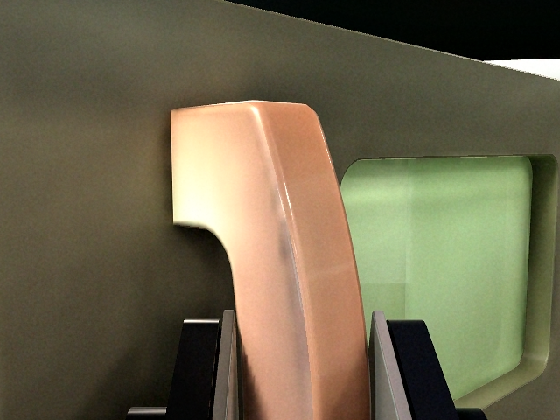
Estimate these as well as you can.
Of the surface at (x=493, y=290) and the surface at (x=186, y=182), the shallower in depth is the surface at (x=186, y=182).
The surface at (x=51, y=199) appears at a camera distance of 0.082 metres.
Between the surface at (x=463, y=307) and the surface at (x=131, y=157), the one lying at greater depth is the surface at (x=463, y=307).
